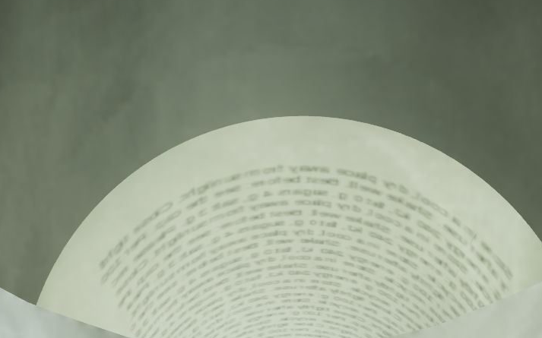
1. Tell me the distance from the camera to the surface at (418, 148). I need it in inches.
3.3 in
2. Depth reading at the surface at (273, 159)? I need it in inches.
3.6 in
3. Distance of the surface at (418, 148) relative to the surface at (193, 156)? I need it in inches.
1.0 in
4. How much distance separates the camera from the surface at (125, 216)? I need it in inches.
3.4 in
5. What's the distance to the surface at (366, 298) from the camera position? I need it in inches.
4.9 in
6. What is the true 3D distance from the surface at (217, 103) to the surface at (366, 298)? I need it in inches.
2.2 in
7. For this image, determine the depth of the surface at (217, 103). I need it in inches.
3.2 in
